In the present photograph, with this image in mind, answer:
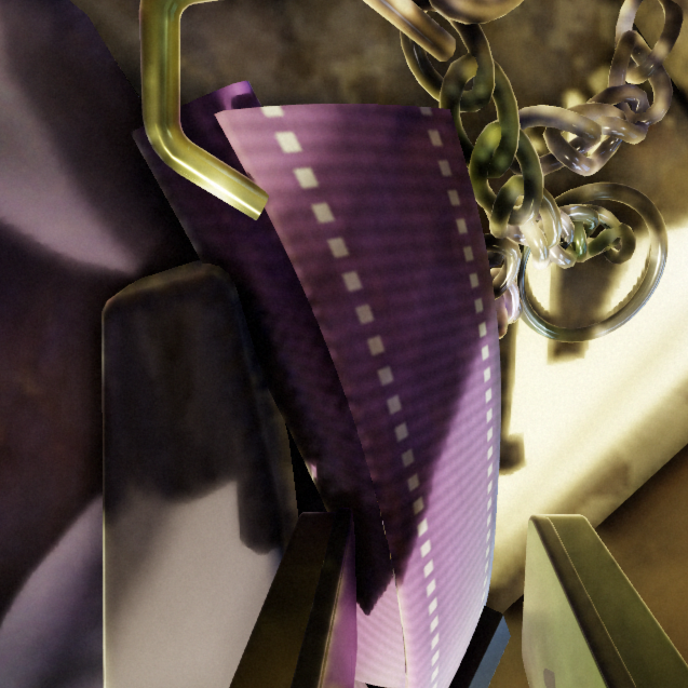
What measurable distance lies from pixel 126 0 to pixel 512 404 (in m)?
0.090

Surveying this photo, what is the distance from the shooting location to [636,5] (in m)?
0.072

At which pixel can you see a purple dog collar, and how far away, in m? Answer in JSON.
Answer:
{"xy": [321, 285], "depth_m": 0.048}

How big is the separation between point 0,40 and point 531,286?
8.0cm

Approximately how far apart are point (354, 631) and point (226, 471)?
28mm

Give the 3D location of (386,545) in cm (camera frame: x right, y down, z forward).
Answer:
(0.6, 2.5, 6.4)

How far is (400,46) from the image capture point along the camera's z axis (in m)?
0.079

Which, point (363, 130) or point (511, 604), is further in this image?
point (511, 604)

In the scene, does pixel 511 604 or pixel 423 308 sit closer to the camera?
pixel 423 308

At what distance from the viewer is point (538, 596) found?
0.058 m

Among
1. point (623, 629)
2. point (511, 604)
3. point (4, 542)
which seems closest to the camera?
point (623, 629)

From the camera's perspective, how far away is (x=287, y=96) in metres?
0.081

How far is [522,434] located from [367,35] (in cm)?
7.6

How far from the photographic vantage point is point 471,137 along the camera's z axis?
0.275 feet

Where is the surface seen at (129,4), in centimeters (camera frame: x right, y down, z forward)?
(-2.9, -4.7, 7.6)

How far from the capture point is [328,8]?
7.7cm

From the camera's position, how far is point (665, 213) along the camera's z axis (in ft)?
0.294

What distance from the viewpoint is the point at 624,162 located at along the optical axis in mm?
86
